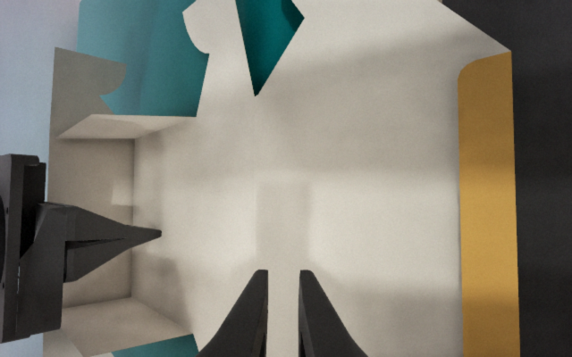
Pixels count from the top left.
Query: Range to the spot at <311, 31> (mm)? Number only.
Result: 185
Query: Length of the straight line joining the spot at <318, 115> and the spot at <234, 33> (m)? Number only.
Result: 0.067
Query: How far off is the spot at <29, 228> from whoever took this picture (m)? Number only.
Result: 0.256
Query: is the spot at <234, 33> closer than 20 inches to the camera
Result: yes
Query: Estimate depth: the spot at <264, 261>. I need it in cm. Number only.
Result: 19.9
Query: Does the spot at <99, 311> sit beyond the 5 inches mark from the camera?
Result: yes
